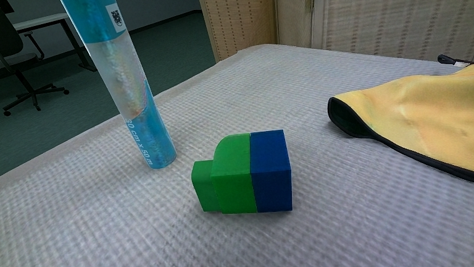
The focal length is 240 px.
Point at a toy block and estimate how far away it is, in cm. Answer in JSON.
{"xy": [273, 161], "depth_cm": 22.8}
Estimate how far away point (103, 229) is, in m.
0.27
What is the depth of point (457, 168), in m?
0.25
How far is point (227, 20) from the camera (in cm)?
127.7
